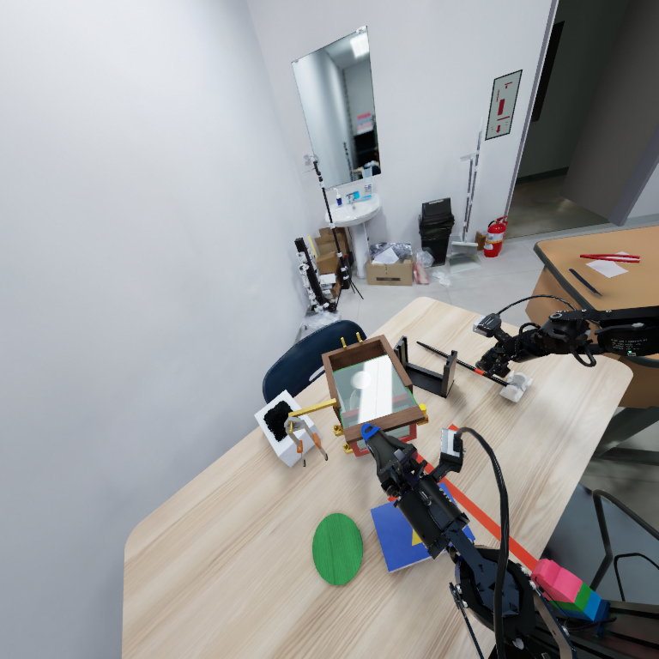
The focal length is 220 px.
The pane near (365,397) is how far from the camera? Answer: The camera is 40.8 cm from the pane near (365,397).
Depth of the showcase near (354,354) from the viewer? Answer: About 52.2 cm.
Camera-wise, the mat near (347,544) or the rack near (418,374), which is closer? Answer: The mat sits closer.
